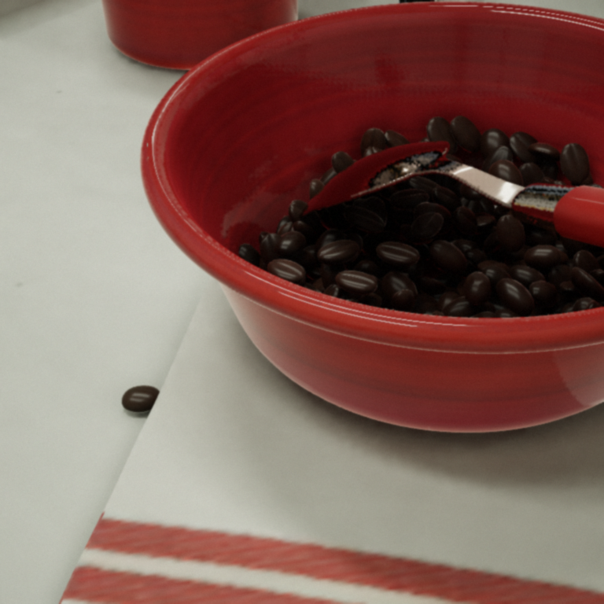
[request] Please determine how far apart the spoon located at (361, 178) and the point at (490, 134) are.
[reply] 6.7 centimetres.
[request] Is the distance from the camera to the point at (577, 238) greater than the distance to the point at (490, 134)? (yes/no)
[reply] No.
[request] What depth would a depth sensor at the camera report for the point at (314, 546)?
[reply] 26.4 centimetres.
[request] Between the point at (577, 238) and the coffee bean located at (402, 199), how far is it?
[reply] 7.9 centimetres.
